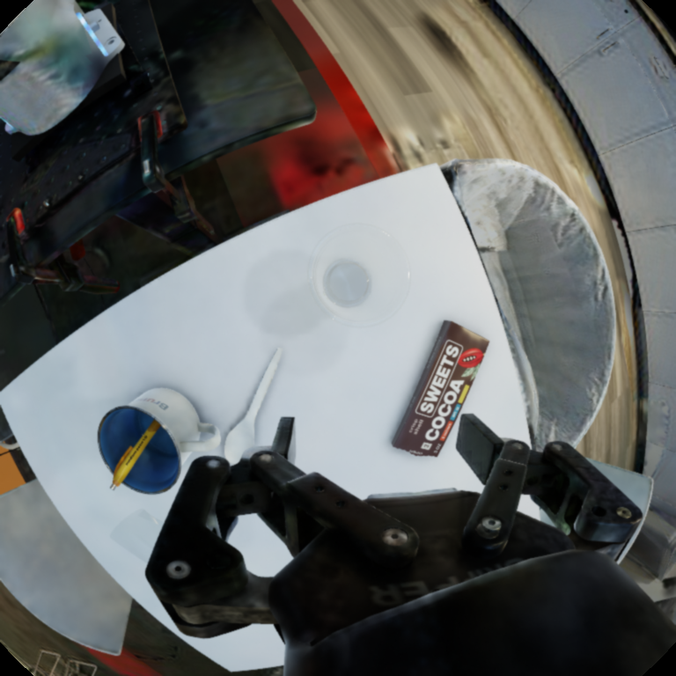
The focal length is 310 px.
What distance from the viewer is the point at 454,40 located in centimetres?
100.3

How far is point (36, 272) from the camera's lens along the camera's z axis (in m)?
0.239

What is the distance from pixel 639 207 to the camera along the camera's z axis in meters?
0.956

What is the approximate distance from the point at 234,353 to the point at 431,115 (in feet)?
4.183

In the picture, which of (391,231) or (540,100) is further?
(540,100)

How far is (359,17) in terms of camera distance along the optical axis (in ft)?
3.063

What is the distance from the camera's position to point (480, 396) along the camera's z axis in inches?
15.23

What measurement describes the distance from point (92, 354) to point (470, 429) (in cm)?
41.4

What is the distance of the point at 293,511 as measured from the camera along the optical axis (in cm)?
8.2

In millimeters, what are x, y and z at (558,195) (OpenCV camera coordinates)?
(368, -237, 395)

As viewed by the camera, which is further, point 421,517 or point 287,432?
point 287,432

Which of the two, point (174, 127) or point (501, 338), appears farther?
point (501, 338)

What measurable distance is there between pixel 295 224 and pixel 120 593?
971 millimetres

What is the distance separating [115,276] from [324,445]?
1051 mm

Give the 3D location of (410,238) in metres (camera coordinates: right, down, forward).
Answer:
(0.086, -0.119, 0.353)

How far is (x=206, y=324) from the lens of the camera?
331mm

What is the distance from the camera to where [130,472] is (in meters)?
0.264
